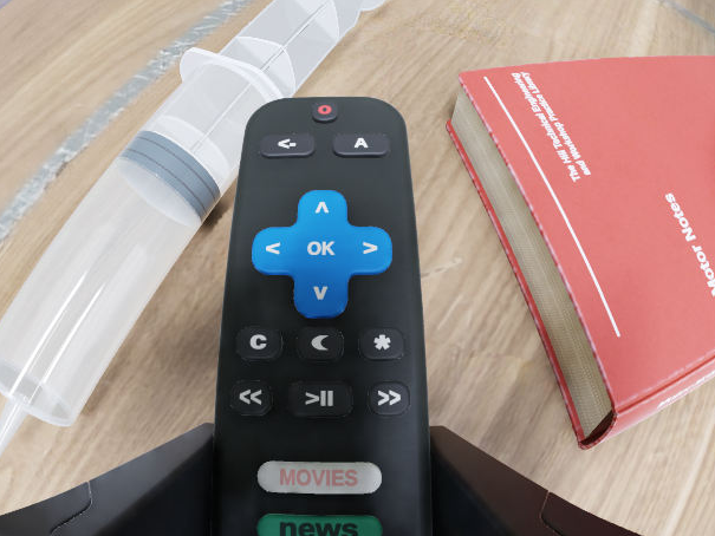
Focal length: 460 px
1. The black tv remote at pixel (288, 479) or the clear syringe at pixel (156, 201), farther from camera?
clear syringe
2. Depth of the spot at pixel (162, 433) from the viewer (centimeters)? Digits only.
17
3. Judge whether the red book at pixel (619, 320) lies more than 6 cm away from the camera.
Yep
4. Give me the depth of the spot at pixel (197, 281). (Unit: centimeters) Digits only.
19
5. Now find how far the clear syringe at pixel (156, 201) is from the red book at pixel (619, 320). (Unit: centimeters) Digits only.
18
